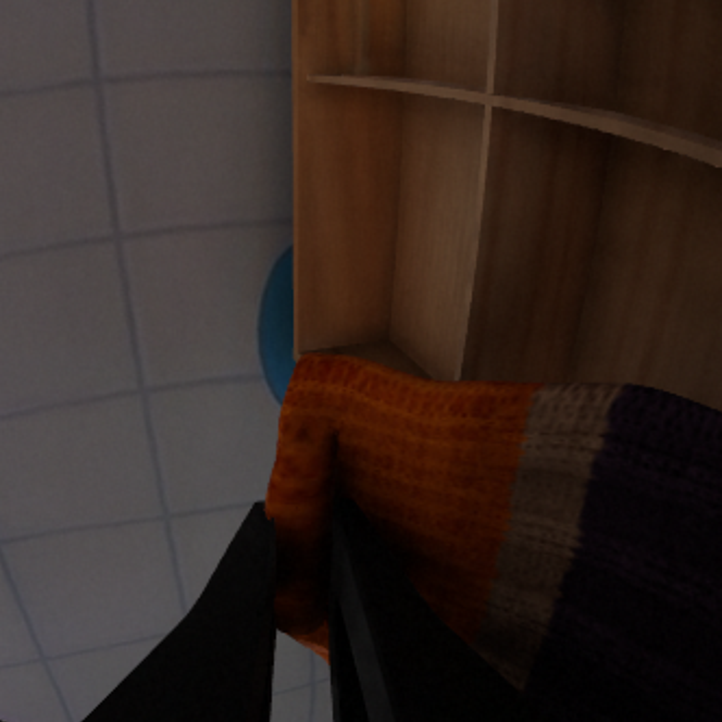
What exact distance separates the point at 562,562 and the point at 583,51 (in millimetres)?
116

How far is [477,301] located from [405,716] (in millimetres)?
114

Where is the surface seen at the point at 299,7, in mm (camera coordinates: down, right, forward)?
(-122, -17, 200)

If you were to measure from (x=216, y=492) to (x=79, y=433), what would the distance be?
7.2 centimetres

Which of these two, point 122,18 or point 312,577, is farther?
point 122,18

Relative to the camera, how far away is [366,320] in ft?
0.871

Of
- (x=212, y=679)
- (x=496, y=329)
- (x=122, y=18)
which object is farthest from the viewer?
(x=122, y=18)

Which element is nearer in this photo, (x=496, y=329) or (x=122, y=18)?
(x=496, y=329)

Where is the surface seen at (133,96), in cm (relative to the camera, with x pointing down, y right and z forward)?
(-9.9, -7.8, 21.3)

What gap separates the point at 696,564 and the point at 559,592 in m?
0.018

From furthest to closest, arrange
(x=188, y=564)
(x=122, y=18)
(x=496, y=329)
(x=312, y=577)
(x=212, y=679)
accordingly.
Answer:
(x=188, y=564) > (x=122, y=18) > (x=496, y=329) > (x=312, y=577) > (x=212, y=679)

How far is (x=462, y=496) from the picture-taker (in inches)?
3.15

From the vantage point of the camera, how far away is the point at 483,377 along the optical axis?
0.161 m

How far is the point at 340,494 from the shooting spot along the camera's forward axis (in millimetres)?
95

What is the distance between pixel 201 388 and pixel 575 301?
163 mm

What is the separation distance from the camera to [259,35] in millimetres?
223

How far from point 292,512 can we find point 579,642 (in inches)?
1.63

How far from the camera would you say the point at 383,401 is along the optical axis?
0.286ft

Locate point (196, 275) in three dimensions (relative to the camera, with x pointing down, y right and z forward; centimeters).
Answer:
(-3.5, -6.4, 24.8)

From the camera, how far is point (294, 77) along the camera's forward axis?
0.699 ft

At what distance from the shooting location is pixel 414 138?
22.9 centimetres

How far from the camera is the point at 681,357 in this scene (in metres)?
0.137

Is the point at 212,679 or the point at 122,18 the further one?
the point at 122,18
